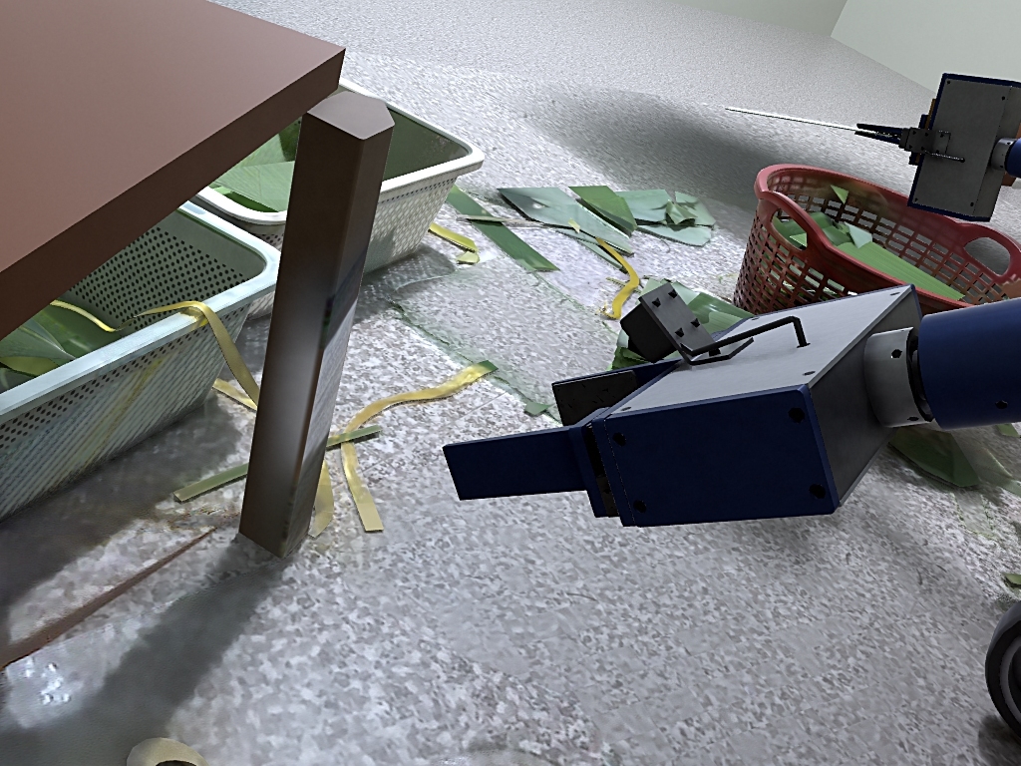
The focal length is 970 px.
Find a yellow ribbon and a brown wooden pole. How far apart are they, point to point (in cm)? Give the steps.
Yellow ribbon: pixel (356, 422), depth ≈ 104.6 cm
Brown wooden pole: pixel (337, 189), depth ≈ 65.6 cm
Gap in the image plane ≈ 18.0 cm
Depth gap = 104.6 − 65.6 = 39.0 cm
Distance = √(gap in the image plane² + depth gap²) = √(18.0² + 39.0²) = 43.0 cm
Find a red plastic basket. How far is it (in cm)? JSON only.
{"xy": [798, 184], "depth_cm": 159.5}
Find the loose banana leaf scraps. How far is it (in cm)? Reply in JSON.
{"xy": [635, 200], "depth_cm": 182.0}
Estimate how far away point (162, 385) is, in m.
0.886
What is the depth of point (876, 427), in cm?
36.3
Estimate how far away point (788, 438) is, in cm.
32.0
